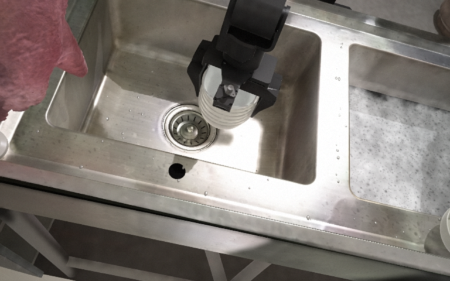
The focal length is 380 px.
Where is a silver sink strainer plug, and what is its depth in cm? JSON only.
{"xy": [195, 133], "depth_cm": 79.9}
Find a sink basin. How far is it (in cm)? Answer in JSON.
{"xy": [428, 82], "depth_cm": 77.7}
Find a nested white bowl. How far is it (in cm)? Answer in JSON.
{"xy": [208, 116], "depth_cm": 60.7}
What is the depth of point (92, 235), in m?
1.181
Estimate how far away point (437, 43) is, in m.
0.750
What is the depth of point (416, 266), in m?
0.406
